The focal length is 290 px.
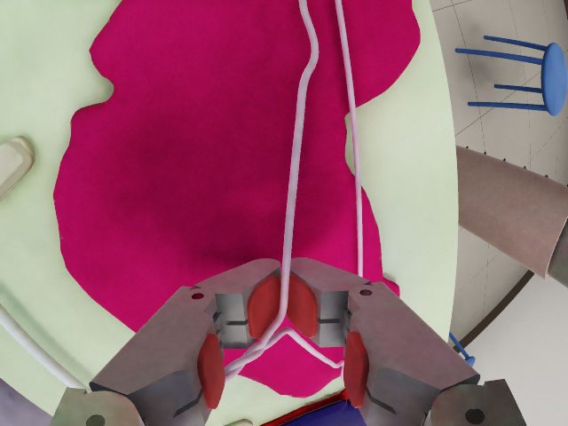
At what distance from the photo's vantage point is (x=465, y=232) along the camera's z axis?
5.138 ft

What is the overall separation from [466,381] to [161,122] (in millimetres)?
187

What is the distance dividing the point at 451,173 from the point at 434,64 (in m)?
0.120

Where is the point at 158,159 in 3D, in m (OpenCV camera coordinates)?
(-0.076, -0.032, 0.165)

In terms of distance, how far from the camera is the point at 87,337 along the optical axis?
0.218 m

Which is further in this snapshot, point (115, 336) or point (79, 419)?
point (115, 336)

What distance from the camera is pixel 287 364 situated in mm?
279

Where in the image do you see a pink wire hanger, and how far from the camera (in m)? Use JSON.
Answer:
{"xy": [294, 169], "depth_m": 0.141}

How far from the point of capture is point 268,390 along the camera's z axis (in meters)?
0.330

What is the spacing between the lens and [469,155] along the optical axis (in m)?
0.477

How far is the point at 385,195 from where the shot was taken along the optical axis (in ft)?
0.861

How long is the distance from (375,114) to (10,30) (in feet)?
0.953

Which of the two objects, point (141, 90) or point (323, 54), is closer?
point (141, 90)

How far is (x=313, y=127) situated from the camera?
188 millimetres

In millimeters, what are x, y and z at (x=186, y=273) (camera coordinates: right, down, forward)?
(-70, 44, 202)

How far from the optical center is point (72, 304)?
201 millimetres

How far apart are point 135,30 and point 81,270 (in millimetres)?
164

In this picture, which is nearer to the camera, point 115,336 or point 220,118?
point 220,118
